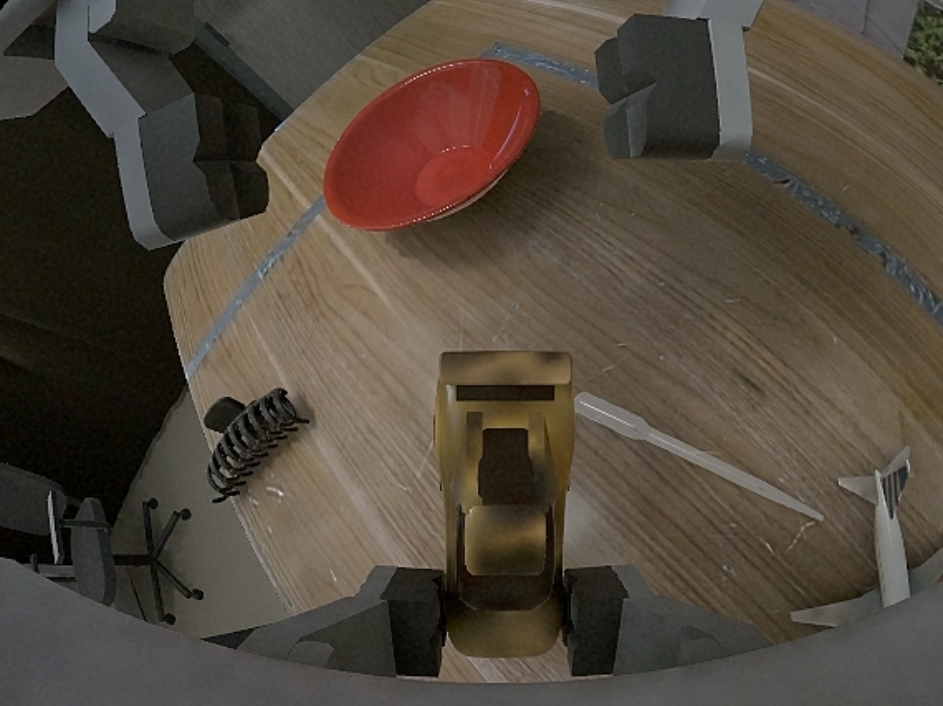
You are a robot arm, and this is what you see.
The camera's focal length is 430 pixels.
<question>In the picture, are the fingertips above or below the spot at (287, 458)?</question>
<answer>below</answer>
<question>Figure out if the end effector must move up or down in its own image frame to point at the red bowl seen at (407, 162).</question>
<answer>up</answer>
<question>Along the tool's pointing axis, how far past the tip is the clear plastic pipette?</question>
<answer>13.4 cm</answer>
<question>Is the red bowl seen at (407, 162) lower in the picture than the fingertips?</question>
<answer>no</answer>
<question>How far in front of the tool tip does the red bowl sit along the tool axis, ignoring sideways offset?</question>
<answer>22.7 cm</answer>
